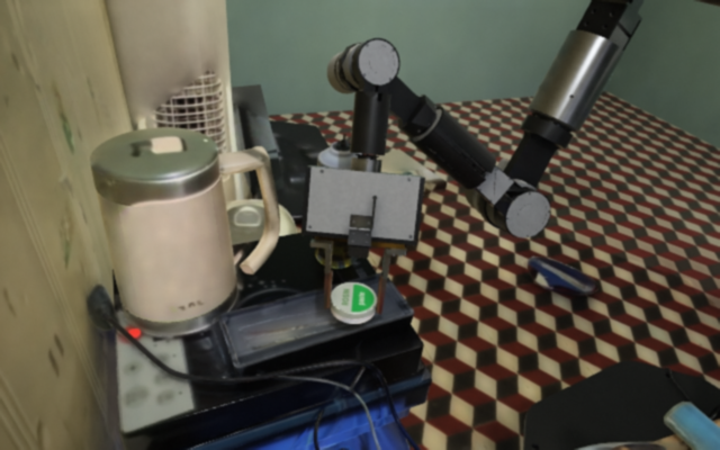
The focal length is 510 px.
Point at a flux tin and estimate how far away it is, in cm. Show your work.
Pixel: (359, 305)
Edge pixels: (329, 303), (376, 303)
Size in the image = 376 - 329 = 47 px
Physical size ≈ 5.9 cm
Distance from the camera = focal length · physical size / size in the image = 510 · 5.9 / 47 = 64.0 cm
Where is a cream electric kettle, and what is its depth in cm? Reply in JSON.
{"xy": [174, 237], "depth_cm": 59.2}
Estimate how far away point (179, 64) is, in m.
1.464
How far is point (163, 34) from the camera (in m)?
1.417
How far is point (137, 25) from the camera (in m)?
1.411
